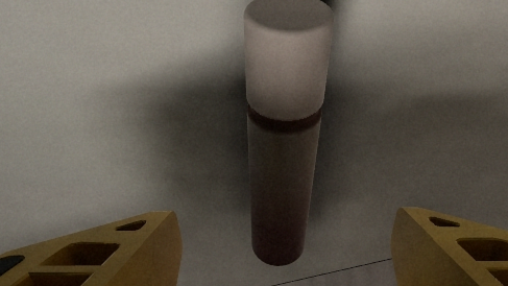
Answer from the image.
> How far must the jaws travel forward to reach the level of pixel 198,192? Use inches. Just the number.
1.5
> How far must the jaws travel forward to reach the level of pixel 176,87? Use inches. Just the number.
1.2
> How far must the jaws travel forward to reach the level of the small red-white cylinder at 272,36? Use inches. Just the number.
0.2
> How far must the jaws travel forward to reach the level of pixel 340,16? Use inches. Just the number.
1.0
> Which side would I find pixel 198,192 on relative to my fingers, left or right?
left
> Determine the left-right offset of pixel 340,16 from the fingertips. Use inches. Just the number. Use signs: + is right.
0.5
